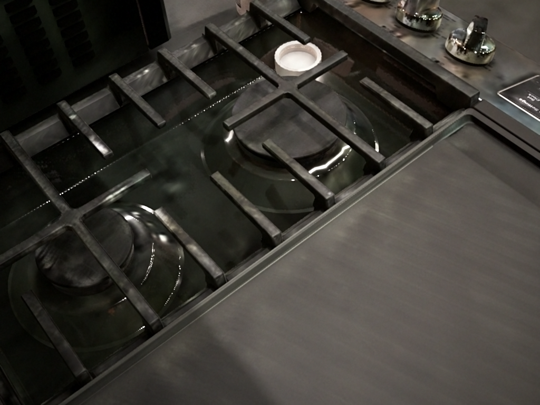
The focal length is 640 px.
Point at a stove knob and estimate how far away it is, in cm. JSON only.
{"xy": [470, 46], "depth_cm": 64.0}
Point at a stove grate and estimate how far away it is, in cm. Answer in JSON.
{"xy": [73, 221], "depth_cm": 50.9}
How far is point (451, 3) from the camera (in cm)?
217.6
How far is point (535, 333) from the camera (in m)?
0.444
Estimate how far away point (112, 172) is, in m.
0.634
